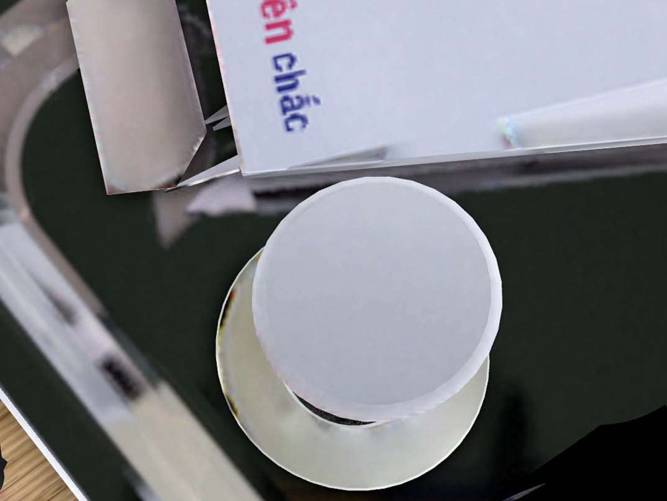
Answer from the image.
**If I'm looking through this camera, how far away is the white glue carton seen at x=346, y=53 (millimetres)? Answer in JSON.**
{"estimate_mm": 155}

**how far away is the spot at x=20, y=346 from the white glue carton seen at x=346, y=53
[millimetres] Answer in JSON.**
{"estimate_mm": 79}

**More than 400 mm between the camera and the spot at x=442, y=18? Answer in JSON.**
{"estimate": false}

**How far away does the spot at x=56, y=110 sit from the point where this was shot (millimetres)? Answer in JSON.**
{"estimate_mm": 173}

